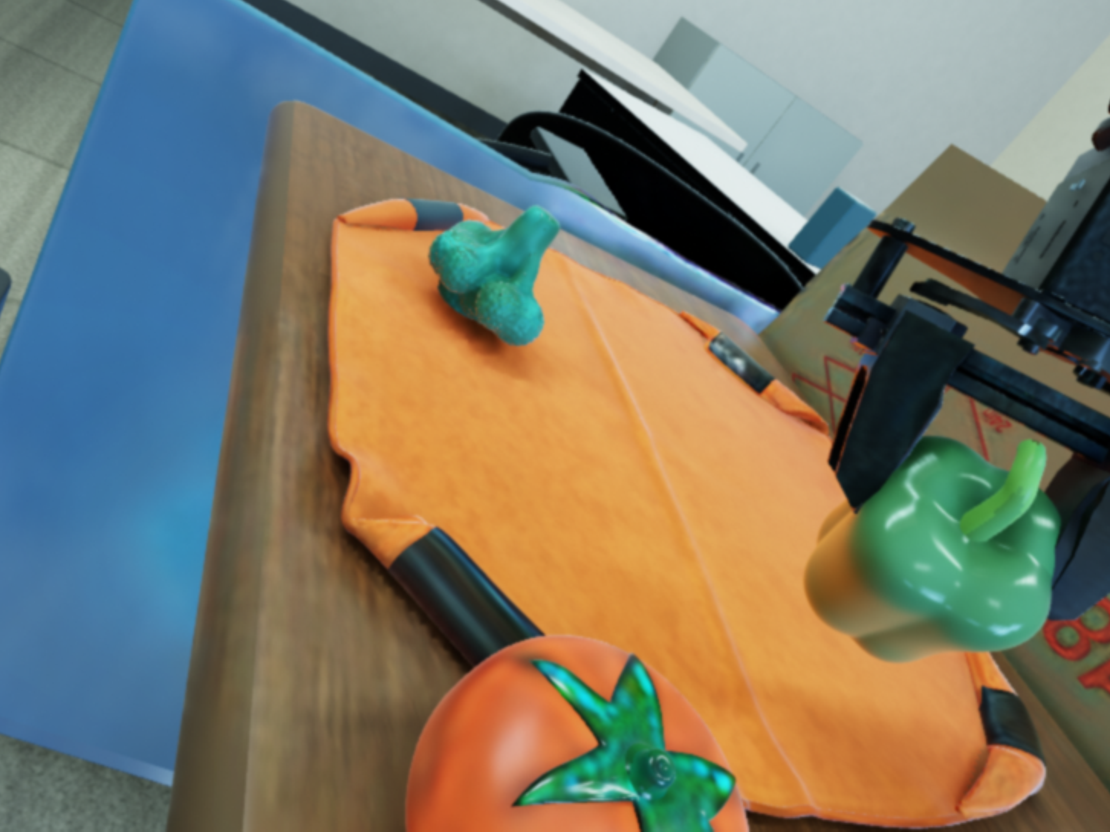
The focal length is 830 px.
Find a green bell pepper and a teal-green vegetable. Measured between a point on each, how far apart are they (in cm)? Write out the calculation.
Green bell pepper: pixel (904, 592), depth ≈ 18.0 cm
Teal-green vegetable: pixel (499, 269), depth ≈ 31.4 cm
Difference across the image ≈ 12.0 cm
Depth difference = 31.4 − 18.0 = 13.4 cm
Distance = √(difference across the image² + depth difference²) = √(12.0² + 13.4²) = 18.0 cm
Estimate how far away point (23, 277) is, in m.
1.38
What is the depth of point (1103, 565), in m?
0.18
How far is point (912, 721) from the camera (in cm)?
27.3
